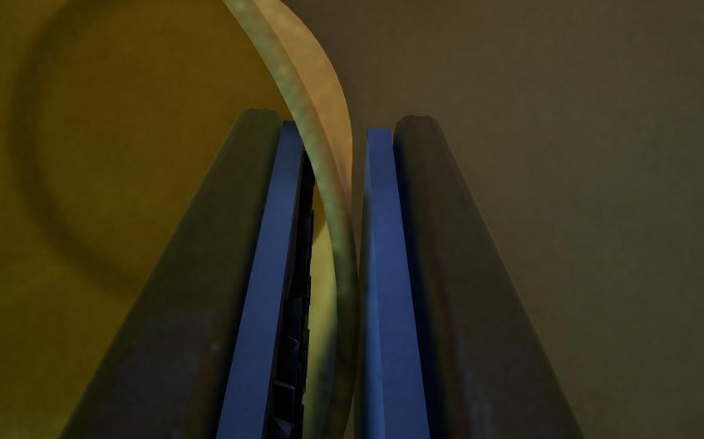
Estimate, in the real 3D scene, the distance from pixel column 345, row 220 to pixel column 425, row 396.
Around 0.021 metres, point to point.
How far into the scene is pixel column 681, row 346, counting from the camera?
That's 0.176 metres.
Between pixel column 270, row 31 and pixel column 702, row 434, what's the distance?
I'd say 0.145 metres.
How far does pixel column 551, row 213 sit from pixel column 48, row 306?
About 0.090 metres apart.
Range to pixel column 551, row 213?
Somewhere near 0.175 metres.
